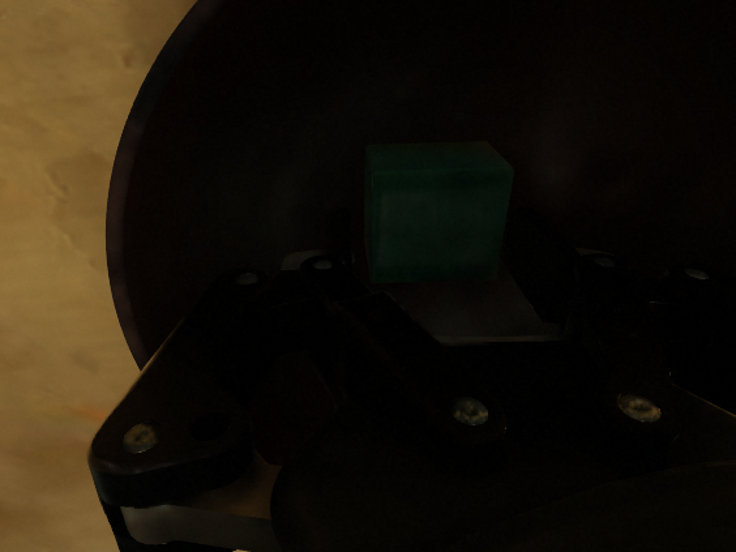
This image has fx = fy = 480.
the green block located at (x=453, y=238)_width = 0.042 metres
